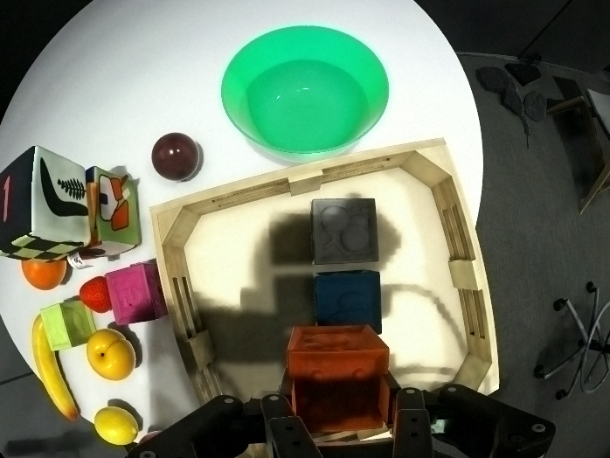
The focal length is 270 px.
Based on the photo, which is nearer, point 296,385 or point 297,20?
point 296,385

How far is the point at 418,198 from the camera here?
0.907 ft

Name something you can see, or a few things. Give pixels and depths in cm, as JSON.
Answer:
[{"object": "yellow banana", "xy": [46, 360], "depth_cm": 22.0}, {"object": "swivel chair", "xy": [582, 343], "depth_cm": 81.1}, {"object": "printed cube", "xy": [24, 225], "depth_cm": 11.5}, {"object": "green bowl", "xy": [315, 109], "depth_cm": 29.0}, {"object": "orange block", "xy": [327, 399], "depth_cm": 12.6}, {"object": "gray block", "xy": [334, 230], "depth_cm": 21.7}]

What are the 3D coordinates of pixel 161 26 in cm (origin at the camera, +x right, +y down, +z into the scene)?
(-25.1, -34.5, 31.8)

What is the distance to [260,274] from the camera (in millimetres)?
266

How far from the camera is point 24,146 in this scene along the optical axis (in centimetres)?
29.3

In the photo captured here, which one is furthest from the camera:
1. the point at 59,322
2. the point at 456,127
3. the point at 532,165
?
the point at 532,165

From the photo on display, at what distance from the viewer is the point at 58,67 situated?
0.316 metres

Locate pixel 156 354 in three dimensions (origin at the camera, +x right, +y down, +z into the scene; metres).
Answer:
(-0.174, 0.147, 0.257)

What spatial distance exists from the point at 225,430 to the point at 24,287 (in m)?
0.469

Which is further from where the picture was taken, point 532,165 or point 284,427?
point 532,165

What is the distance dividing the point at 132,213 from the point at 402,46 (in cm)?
42.5

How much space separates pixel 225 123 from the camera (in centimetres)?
29.1

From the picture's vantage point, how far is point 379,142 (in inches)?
11.37

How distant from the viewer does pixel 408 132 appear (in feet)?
0.955

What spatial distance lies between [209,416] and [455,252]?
10.82 inches

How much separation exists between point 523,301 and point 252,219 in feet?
4.585

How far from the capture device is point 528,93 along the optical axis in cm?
112.3
